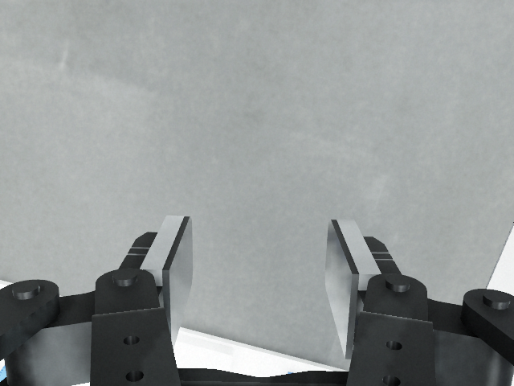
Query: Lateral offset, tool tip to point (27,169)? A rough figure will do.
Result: left by 8 inches
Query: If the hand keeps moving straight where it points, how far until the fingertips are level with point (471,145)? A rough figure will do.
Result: 11 inches
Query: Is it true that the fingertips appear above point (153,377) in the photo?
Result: yes
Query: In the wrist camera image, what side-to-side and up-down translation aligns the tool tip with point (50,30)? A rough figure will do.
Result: left by 6 inches, then up by 2 inches
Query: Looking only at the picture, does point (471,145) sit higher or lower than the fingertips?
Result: higher
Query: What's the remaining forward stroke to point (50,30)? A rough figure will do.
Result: 12 inches
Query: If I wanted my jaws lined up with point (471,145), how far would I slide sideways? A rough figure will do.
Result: right by 7 inches
